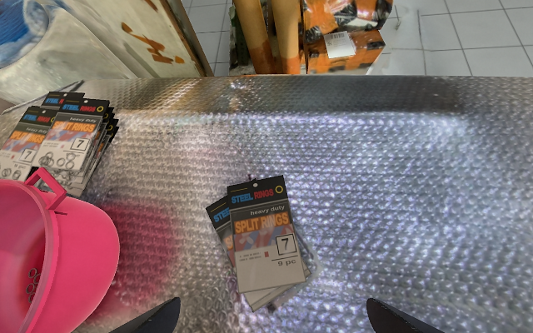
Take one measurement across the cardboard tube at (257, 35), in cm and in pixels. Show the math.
Physical size ≈ 7.0 cm
Edges: (245, 39), (267, 33)
Size in pixels = √((267 − 245)² + (39 − 33)²) = 23 px
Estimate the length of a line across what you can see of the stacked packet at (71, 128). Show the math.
Physical size ≈ 11.0 cm
Edges: (55, 168), (85, 98)
Size in pixels = √((85 − 55)² + (168 − 98)²) = 76 px
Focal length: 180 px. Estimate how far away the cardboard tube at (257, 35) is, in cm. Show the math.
Depth = focal length × physical size / size in pixels = 180 × 7.0 / 23 = 54.8 cm
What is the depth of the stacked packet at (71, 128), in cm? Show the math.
Depth = focal length × physical size / size in pixels = 180 × 11.0 / 76 = 26.1 cm
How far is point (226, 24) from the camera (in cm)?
139.1
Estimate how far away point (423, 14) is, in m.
1.20
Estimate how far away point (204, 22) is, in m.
1.43
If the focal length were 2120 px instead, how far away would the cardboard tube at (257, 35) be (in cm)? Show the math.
Depth = focal length × physical size / size in pixels = 2120 × 7.0 / 23 = 645.2 cm
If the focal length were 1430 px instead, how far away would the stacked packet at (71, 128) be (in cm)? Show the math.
Depth = focal length × physical size / size in pixels = 1430 × 11.0 / 76 = 207.0 cm
